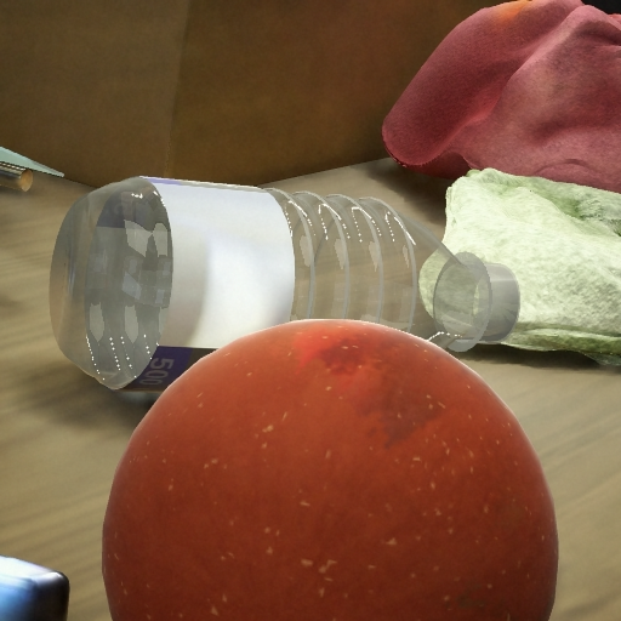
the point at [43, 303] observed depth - 54.9 cm
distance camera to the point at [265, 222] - 46.7 cm
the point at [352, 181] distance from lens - 87.1 cm
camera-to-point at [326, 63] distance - 84.8 cm
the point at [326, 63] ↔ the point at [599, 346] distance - 31.4 cm
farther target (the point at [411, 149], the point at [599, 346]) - the point at [411, 149]
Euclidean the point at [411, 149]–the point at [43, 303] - 35.9 cm
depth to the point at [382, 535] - 25.4 cm
